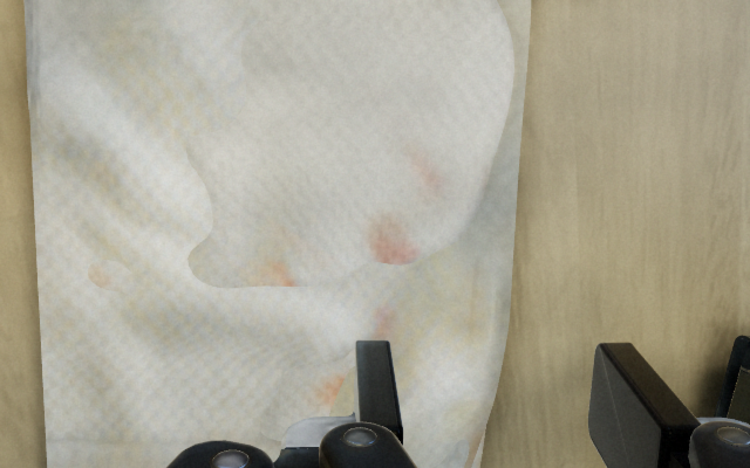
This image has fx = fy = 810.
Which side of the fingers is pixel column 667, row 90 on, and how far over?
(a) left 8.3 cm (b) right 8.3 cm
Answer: (b)
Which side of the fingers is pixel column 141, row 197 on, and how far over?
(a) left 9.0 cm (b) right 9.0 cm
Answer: (a)
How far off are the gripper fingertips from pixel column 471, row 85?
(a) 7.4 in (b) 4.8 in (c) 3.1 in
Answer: (b)
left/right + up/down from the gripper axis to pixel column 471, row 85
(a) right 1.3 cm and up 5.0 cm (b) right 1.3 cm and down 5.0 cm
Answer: (a)
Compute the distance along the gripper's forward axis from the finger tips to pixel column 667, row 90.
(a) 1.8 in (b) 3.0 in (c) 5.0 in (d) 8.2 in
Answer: (c)
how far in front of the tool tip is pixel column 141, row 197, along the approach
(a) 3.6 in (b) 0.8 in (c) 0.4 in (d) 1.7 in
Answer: (a)
